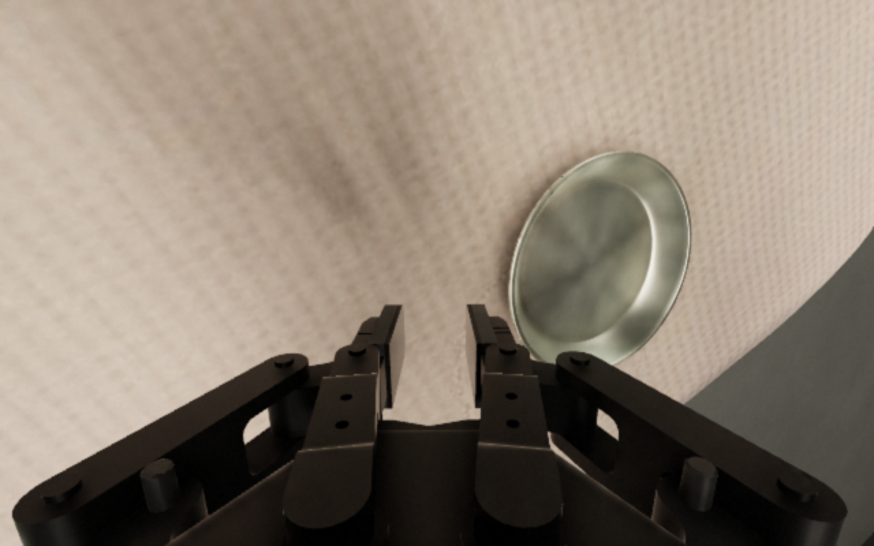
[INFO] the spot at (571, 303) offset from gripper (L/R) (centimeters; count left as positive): -8.7
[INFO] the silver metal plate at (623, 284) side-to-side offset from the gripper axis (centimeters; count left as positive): -12.7
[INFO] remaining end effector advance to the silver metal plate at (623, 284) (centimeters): 12.7
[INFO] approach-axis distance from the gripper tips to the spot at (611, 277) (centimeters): 12.1
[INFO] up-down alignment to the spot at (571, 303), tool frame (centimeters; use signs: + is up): -2.7
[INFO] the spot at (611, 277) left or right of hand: right
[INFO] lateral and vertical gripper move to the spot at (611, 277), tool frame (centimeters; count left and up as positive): [-11.6, -1.3]
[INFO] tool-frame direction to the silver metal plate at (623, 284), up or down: down
